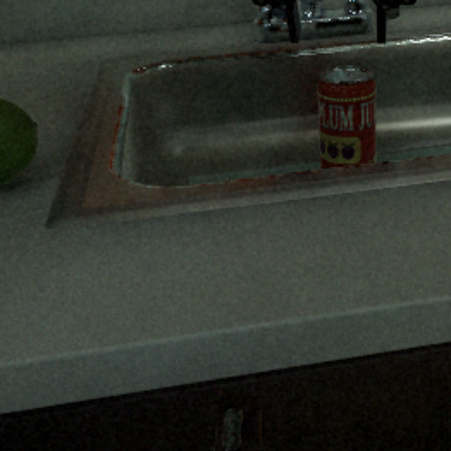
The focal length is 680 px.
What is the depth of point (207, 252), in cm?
35.3
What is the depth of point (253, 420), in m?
0.238
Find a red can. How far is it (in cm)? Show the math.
Position in the image: (339, 124)
Endpoints: (318, 117), (375, 115)
Size in pixels = sqrt((375 - 318)^2 + (117 - 115)^2) = 57 px
Actual size: about 5.4 cm
Distance from the camera = focal length * actual size / size in pixels = 680 * 5.4 / 57 = 64.4 cm
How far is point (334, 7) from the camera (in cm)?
87.3
